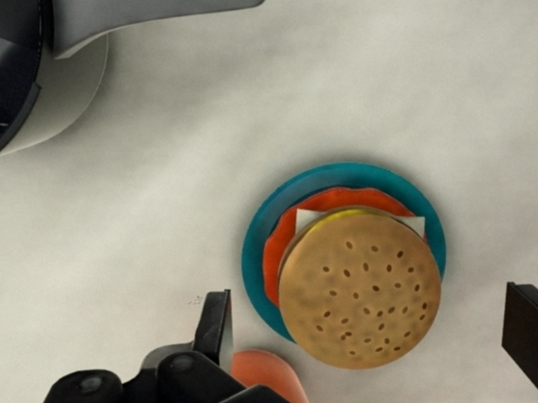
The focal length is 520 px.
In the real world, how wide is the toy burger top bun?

6.4 centimetres.

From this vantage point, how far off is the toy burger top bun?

19.9 centimetres.

